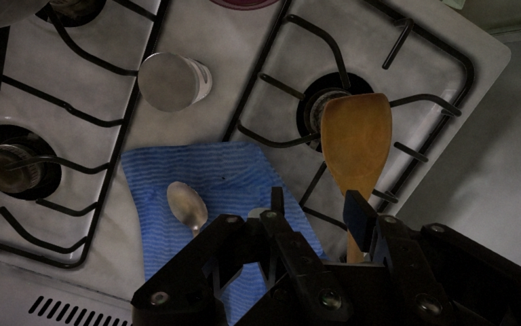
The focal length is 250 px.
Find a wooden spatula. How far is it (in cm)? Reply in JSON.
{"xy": [366, 136], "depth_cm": 26.1}
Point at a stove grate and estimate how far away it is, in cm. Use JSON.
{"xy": [469, 64], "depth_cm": 27.7}
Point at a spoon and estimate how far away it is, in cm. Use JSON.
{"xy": [193, 205], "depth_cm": 28.0}
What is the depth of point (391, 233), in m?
0.109
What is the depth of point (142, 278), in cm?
35.7
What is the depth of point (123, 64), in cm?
28.7
